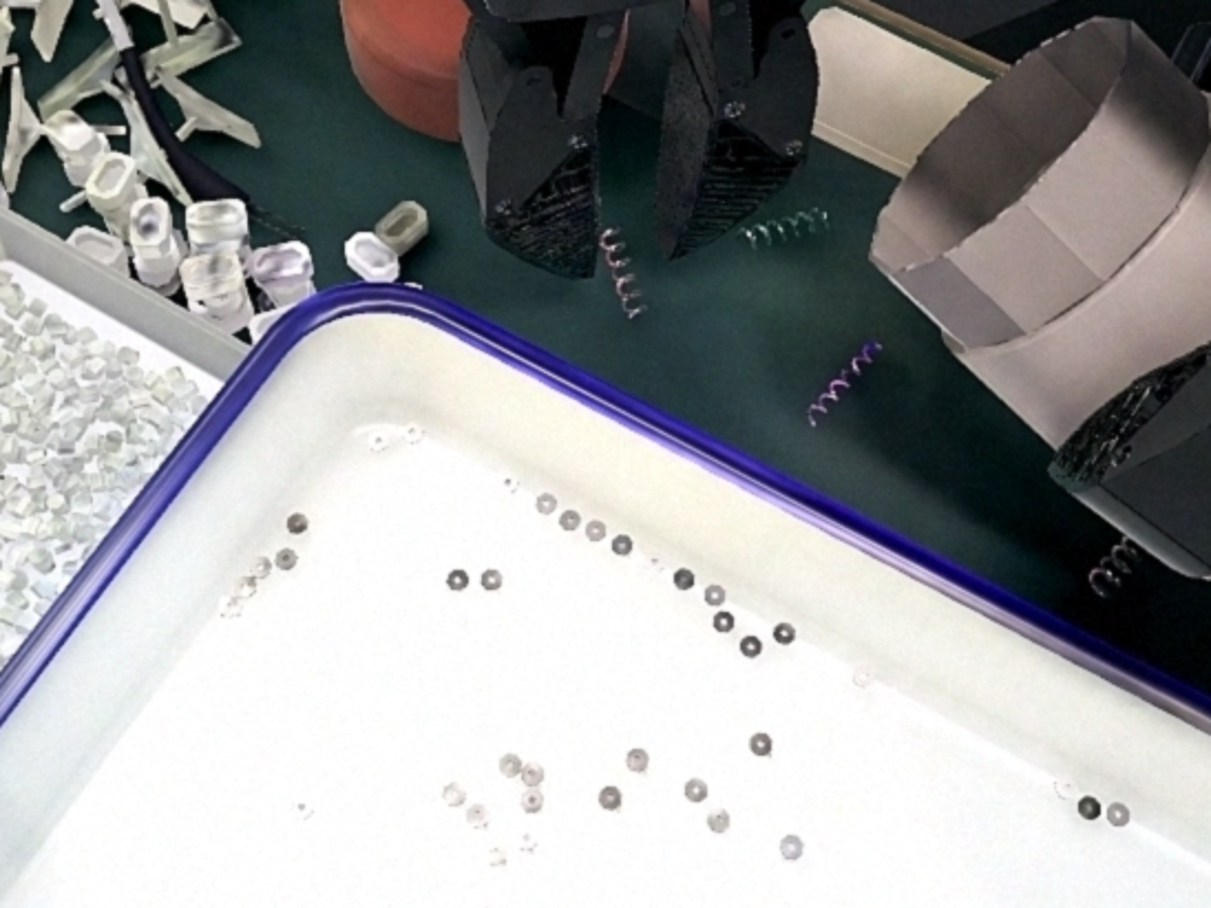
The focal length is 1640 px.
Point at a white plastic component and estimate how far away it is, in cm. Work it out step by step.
Pixel: (213, 215)
Opposite edges: (185, 224), (247, 217)
Size in pixels = √((247 - 185)² + (224 - 217)²) = 62 px
Real size ≈ 1.5 cm
Distance = focal length · real size / size in pixels = 1640 · 1.5 / 62 = 39.7 cm
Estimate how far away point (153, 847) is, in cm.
34.0
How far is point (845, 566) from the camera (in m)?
0.364
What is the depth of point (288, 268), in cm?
39.7
